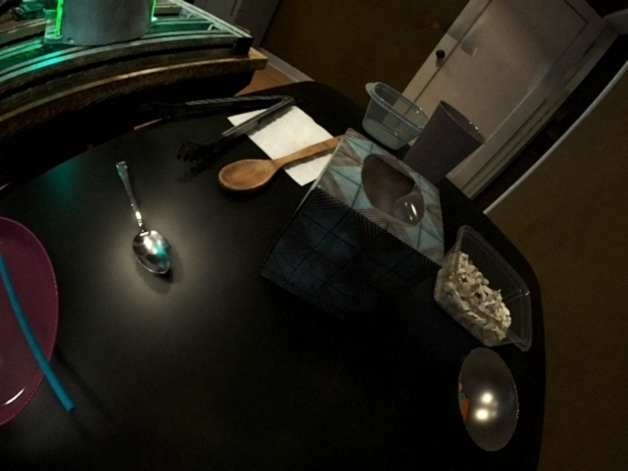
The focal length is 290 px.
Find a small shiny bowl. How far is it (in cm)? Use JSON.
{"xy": [482, 388], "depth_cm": 29.6}
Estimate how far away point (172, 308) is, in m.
0.23
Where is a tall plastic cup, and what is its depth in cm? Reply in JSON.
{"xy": [443, 141], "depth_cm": 38.1}
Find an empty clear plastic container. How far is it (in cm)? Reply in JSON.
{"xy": [404, 118], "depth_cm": 52.1}
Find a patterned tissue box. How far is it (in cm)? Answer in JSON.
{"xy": [377, 232], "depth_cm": 20.1}
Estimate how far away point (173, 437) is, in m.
0.17
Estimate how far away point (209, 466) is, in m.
0.16
